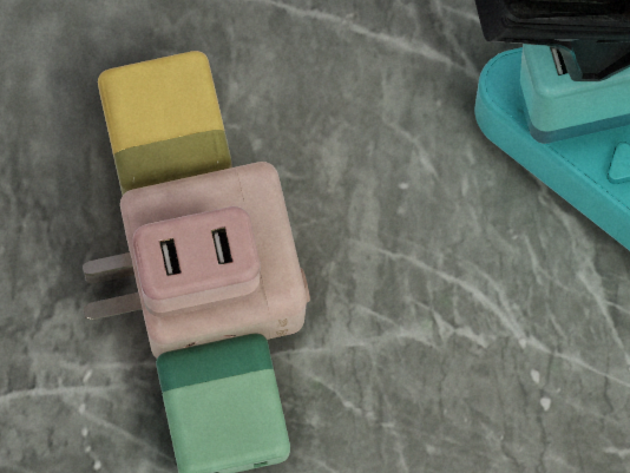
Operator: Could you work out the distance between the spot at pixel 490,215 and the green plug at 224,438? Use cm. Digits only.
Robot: 13.8
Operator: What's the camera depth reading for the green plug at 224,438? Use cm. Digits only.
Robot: 109.7
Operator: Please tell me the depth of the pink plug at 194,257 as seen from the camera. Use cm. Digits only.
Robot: 103.9
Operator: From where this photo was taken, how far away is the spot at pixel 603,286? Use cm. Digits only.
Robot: 114.6
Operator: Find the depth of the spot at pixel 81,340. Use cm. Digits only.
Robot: 113.8
